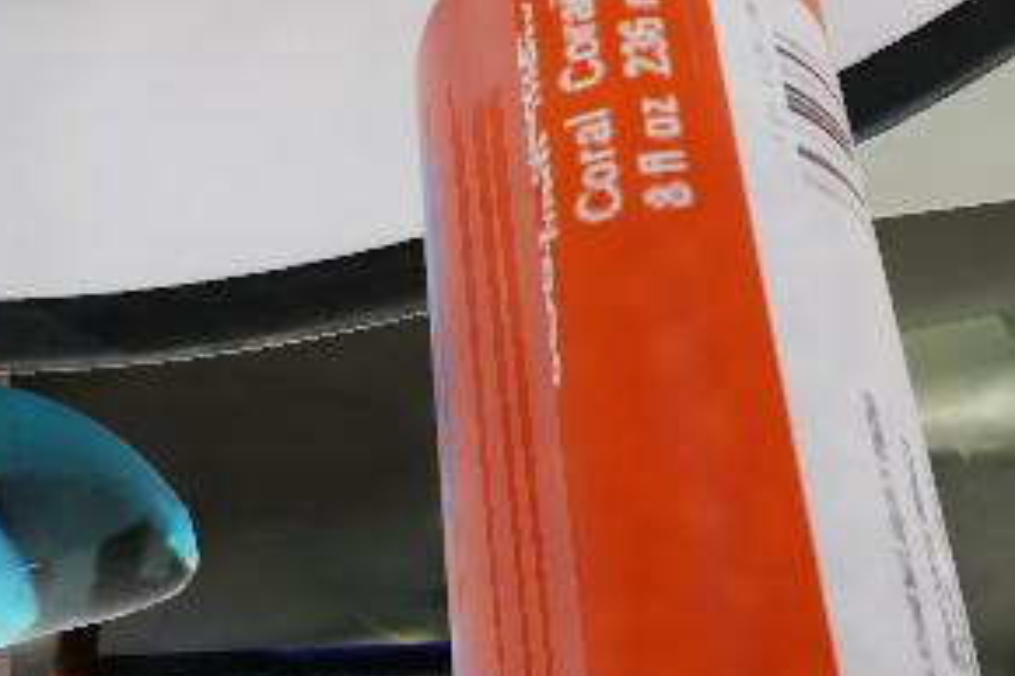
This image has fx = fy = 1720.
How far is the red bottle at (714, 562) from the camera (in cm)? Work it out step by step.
Actual span ~ 4.8 cm
Edges: (451, 625), (941, 508)
Span in pixels = sqrt((941 - 451)**2 + (625 - 508)**2) = 504 px
Distance = focal length * actual span / span in pixels = 1720 * 4.8 / 504 = 16.4 cm
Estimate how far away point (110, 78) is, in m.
0.620
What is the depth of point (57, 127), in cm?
61.6
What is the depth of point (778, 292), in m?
0.166
